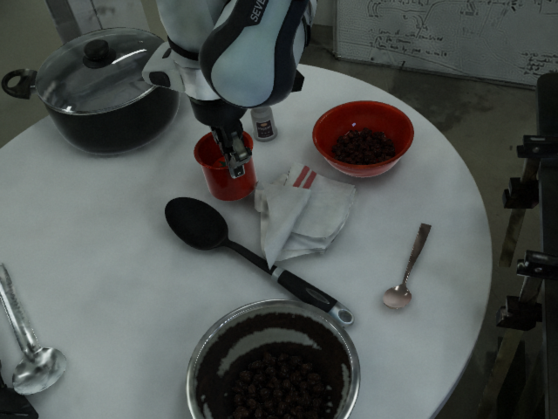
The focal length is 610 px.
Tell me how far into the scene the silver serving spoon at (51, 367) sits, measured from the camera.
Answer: The silver serving spoon at (51, 367) lies at roughly 81.5 cm from the camera.
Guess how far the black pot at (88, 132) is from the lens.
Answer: The black pot at (88, 132) has a depth from the camera of 104.5 cm.
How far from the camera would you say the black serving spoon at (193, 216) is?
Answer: The distance from the camera to the black serving spoon at (193, 216) is 95.1 cm.
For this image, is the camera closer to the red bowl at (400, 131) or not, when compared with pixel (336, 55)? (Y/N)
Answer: Y
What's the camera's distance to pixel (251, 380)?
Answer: Pixel (251, 380) appears at a camera distance of 75.9 cm.
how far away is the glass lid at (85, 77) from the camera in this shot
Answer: Along the camera's viewing axis, the glass lid at (85, 77) is 104.9 cm out.
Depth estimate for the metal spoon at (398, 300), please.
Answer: Seen from the camera, the metal spoon at (398, 300) lies at a depth of 81.6 cm.
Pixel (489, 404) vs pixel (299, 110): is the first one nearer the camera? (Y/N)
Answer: Y
